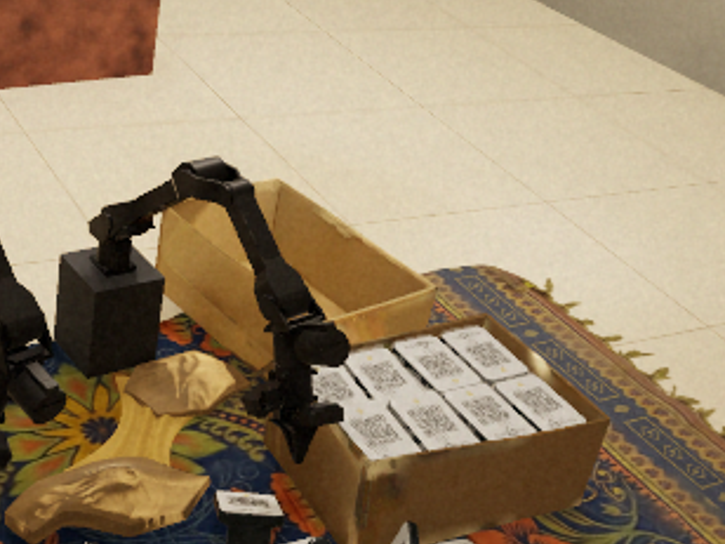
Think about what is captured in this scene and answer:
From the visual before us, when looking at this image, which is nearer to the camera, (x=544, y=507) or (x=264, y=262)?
(x=264, y=262)

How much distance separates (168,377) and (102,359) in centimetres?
12.4

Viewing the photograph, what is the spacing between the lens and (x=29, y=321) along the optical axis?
1661mm

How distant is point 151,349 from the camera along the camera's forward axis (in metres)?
2.30

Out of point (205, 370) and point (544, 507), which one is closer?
point (544, 507)

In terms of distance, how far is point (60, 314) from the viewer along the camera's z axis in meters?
2.28

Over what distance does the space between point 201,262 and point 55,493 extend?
2.045ft

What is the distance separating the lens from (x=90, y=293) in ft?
7.10

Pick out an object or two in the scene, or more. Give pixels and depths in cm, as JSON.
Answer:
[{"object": "brown cardboard packing box", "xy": [514, 488], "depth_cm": 207.8}]

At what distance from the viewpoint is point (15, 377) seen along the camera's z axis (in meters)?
1.67

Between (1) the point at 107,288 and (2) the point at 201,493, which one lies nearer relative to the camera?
(2) the point at 201,493

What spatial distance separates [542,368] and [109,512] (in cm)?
80.0

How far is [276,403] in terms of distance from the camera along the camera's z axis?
1.84m

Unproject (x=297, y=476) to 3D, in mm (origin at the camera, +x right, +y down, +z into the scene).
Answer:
(-109, 344, 2088)

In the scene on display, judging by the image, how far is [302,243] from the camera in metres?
2.66

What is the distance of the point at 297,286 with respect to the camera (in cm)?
187.9

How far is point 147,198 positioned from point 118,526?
0.54m

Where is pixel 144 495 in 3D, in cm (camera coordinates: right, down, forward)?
(-34.2, 35.1, 194.8)
